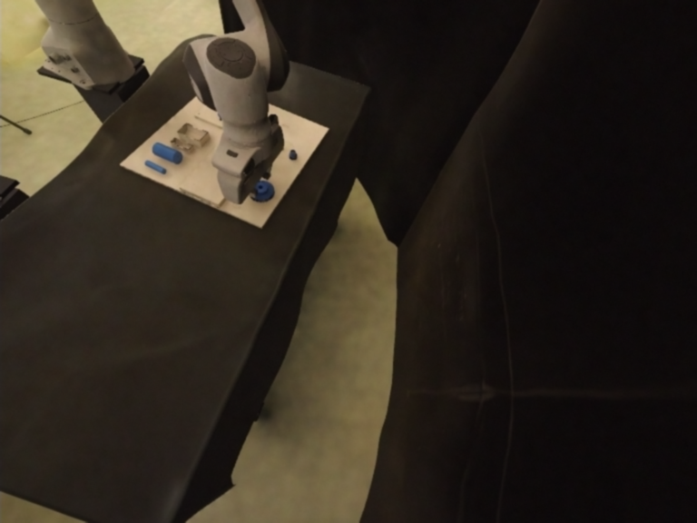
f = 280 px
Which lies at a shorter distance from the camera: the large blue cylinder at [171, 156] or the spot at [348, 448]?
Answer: The large blue cylinder at [171, 156] is closer.
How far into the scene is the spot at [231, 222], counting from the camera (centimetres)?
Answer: It's 66.2 cm away.
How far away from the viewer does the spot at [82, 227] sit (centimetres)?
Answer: About 60.8 cm from the camera.
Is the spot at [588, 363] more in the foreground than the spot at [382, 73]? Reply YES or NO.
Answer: YES
